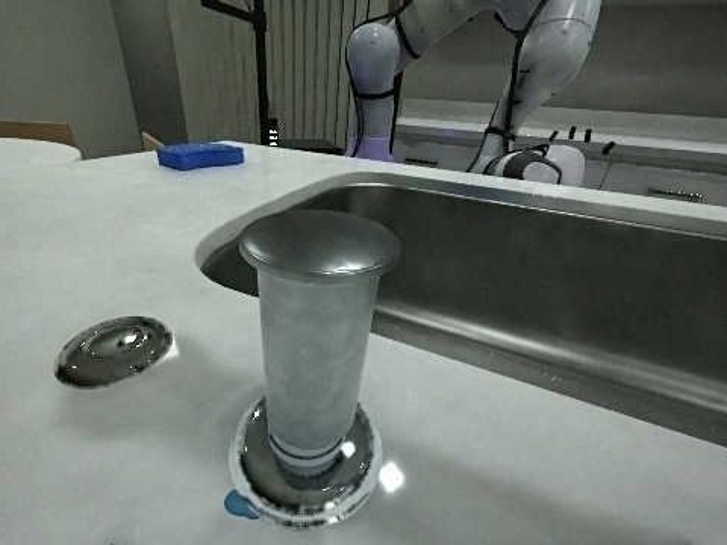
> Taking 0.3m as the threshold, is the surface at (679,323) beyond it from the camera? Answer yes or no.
Yes.
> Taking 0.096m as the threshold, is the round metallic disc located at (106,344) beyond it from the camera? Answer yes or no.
Yes.
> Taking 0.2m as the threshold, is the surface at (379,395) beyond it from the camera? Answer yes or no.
No.
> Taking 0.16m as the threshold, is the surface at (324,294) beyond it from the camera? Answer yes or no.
No.
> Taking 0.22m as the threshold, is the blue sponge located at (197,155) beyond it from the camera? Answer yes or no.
Yes.
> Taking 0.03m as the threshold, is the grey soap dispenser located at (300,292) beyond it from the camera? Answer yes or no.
Yes.
